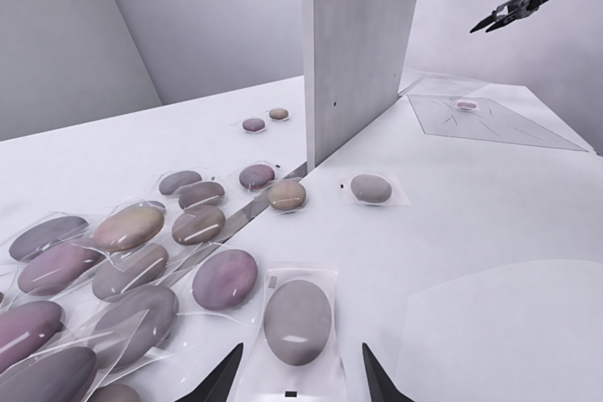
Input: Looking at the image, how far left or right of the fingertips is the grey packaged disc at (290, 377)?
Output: left: 8 millimeters
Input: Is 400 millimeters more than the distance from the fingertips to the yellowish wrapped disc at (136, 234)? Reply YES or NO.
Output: YES
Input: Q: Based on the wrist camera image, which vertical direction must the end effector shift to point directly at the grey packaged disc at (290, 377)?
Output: down
